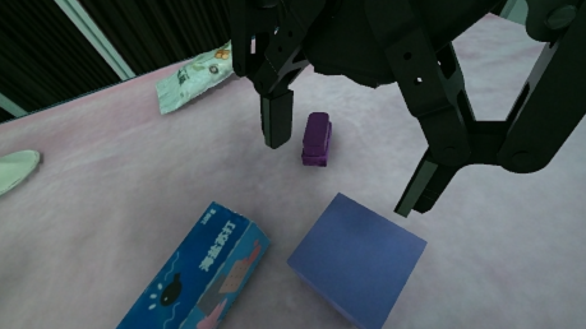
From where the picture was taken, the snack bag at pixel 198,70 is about 39.6cm away.
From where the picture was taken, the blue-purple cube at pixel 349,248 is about 15.7cm away.
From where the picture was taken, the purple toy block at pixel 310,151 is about 26.7cm away.
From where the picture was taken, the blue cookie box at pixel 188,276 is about 17.8cm away.
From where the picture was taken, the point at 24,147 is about 41.4cm away.
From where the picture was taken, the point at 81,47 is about 66.3cm away.
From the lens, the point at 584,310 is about 17.2cm away.
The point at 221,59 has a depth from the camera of 40.4cm.
